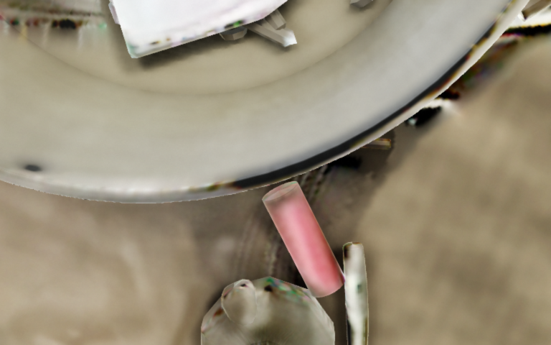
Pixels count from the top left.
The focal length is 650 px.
Estimate the camera's range to pixel [480, 10]. Give it in inches.
4.0
Tell me: pixel [214, 164] or pixel [305, 44], which is nearer the camera?
pixel [214, 164]
depth from camera for pixel [328, 93]
Give it in inches.
5.0
Which is closer to where the photo was taken from, pixel [350, 126] or pixel [366, 22]?
pixel [350, 126]
Where along the depth axis is pixel [150, 4], counting from the camera? Give it in inches.
5.4
Give the 3D distance separating pixel [328, 93] and pixel [366, 22]. Give it in inches.
1.0
Tell me the distance between pixel [305, 44] and pixel [350, 126]. Give it in inches.
1.9
